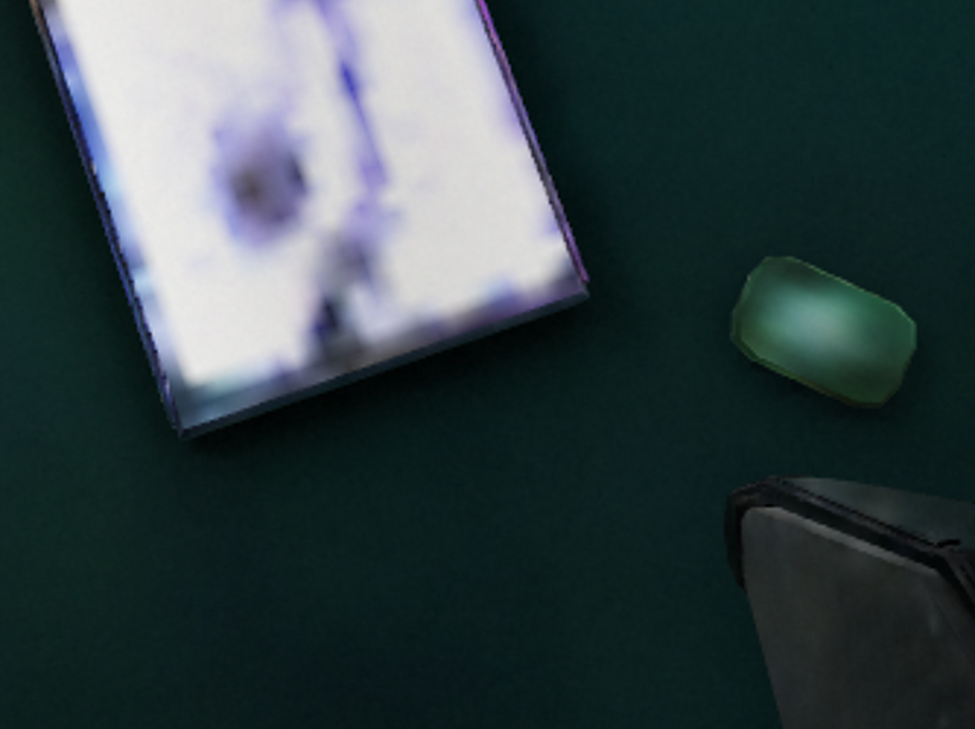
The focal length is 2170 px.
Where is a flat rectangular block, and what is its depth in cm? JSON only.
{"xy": [252, 123], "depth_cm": 13.3}
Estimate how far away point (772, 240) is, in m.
0.137
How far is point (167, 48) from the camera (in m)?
0.134
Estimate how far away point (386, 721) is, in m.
0.131
